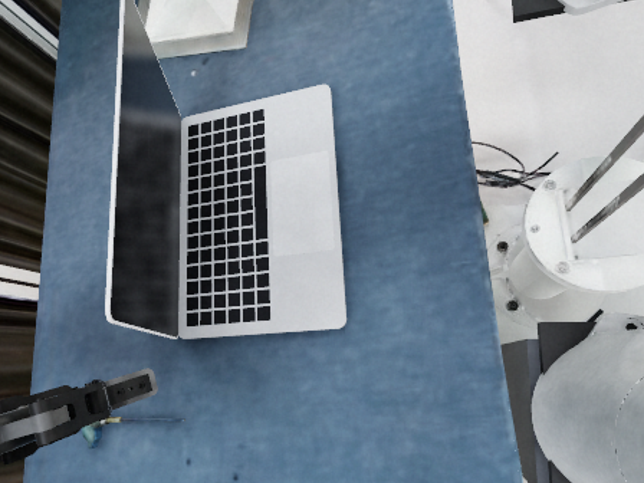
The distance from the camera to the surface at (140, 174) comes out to 378 millimeters.
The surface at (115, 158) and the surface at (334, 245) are 236 millimeters apart.
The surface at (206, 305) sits 486 millimeters from the camera.
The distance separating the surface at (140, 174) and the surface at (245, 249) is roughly 154 millimeters.
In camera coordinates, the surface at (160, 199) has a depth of 439 millimeters.
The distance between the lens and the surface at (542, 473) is 374 millimeters.
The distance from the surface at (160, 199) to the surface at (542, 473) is 455 millimeters.
